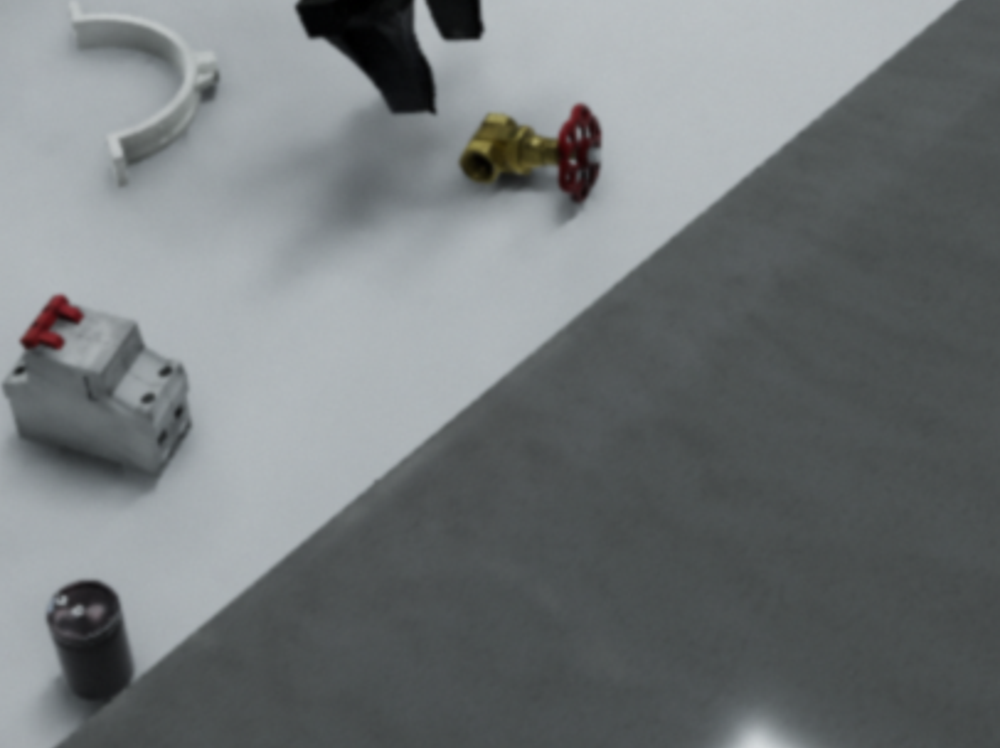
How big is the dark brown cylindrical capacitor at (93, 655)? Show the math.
Actual span ≈ 5.3 cm
Endpoints: (75, 581), (105, 701)
Span in pixels = √((105 − 75)² + (701 − 581)²) = 124 px
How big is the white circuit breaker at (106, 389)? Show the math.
Actual span ≈ 8.6 cm
Endpoints: (19, 359), (191, 420)
Span in pixels = √((191 − 19)² + (420 − 359)²) = 182 px
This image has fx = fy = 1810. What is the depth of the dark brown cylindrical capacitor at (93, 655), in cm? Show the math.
Depth = focal length × actual span ÷ span in pixels = 1810 × 5.3 ÷ 124 = 77.4 cm
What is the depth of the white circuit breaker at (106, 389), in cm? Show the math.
Depth = focal length × actual span ÷ span in pixels = 1810 × 8.6 ÷ 182 = 85.5 cm
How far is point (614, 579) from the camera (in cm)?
66.9
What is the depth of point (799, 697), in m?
0.63
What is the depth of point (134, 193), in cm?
96.6
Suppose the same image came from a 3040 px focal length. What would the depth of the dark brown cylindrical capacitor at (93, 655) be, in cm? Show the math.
Depth = focal length × actual span ÷ span in pixels = 3040 × 5.3 ÷ 124 = 129.9 cm
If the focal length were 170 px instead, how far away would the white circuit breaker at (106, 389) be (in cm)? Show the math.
Depth = focal length × actual span ÷ span in pixels = 170 × 8.6 ÷ 182 = 8.0 cm
